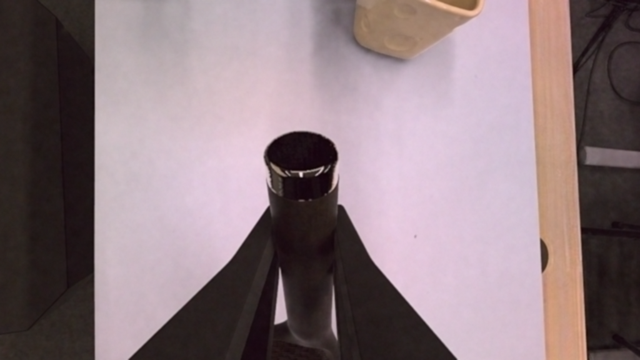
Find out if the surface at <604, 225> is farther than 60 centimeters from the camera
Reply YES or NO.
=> YES
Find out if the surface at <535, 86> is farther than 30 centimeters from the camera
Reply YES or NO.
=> YES
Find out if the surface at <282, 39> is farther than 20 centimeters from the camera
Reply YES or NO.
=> YES
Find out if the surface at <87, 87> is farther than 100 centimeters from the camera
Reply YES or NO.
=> NO
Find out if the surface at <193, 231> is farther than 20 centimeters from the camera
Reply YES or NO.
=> YES
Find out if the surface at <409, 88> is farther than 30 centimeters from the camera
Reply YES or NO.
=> YES
